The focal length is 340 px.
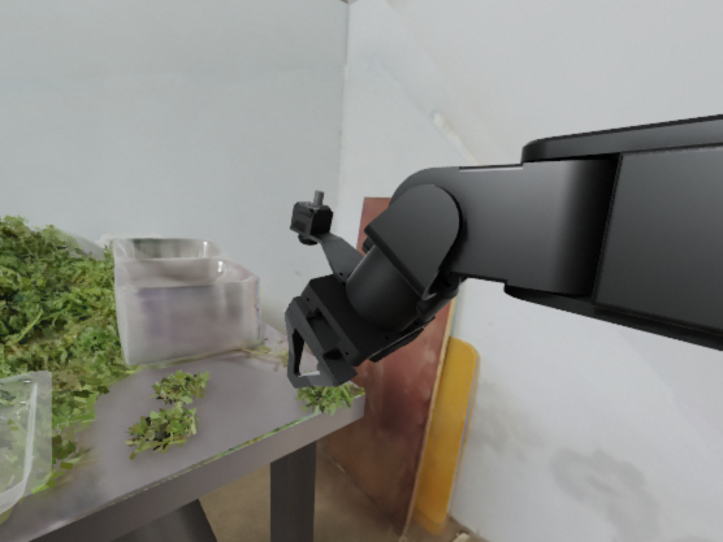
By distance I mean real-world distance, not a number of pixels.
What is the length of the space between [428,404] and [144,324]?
0.825m

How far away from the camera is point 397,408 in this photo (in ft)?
3.389

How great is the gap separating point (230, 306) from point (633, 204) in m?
0.331

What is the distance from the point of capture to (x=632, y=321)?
141 millimetres

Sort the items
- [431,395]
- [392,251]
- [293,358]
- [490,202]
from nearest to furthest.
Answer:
[490,202], [392,251], [293,358], [431,395]

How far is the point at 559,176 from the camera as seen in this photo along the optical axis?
15.2cm

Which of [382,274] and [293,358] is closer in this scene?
[382,274]

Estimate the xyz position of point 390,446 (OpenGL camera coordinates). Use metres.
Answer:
(0.090, -0.550, -1.050)

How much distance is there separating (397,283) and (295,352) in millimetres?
106

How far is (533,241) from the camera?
0.531 feet

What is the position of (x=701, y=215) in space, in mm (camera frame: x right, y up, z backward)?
(110, 18, -118)

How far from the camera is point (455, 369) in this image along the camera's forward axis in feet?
3.132

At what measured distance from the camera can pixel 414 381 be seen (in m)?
0.991

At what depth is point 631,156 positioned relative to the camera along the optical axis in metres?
0.131

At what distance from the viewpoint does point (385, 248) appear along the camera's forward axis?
202 millimetres

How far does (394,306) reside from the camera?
220 millimetres

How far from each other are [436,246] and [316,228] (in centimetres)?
12.2

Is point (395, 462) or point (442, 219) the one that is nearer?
point (442, 219)

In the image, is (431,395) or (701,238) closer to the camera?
(701,238)

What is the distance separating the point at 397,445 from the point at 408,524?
232 mm

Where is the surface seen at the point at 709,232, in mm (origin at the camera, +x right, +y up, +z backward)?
(112, 12, -117)

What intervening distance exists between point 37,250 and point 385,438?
100.6cm

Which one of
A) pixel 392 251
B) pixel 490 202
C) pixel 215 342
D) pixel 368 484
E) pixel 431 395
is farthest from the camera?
pixel 368 484
